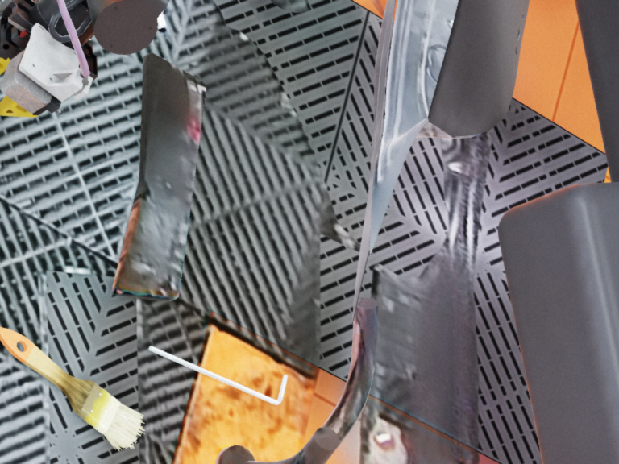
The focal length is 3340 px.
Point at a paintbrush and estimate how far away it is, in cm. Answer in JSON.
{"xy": [126, 424], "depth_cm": 315.3}
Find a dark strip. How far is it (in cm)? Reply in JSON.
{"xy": [137, 266], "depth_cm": 320.9}
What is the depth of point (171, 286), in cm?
322.7
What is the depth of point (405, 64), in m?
3.093
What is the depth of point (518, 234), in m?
3.094
